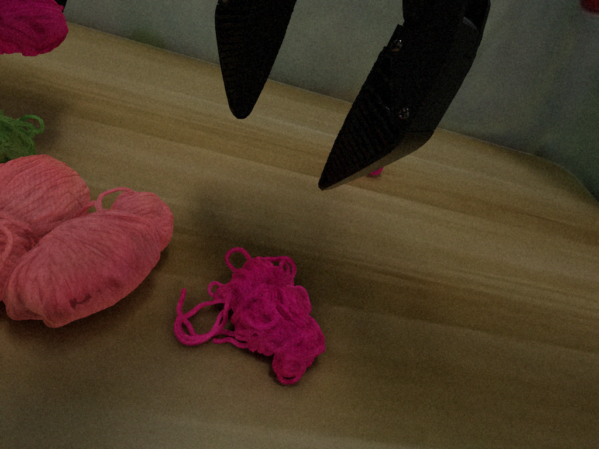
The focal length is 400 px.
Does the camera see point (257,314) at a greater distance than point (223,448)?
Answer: Yes
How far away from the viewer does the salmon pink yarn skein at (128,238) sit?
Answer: From the viewpoint of this photo, the salmon pink yarn skein at (128,238) is 192 mm away.
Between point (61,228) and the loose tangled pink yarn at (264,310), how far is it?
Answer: The vector from the loose tangled pink yarn at (264,310) to point (61,228) has a length of 103 mm.
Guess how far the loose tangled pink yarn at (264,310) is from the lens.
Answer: From the viewpoint of this photo, the loose tangled pink yarn at (264,310) is 202 mm away.
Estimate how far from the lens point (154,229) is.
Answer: Point (154,229) is at a depth of 208 mm.
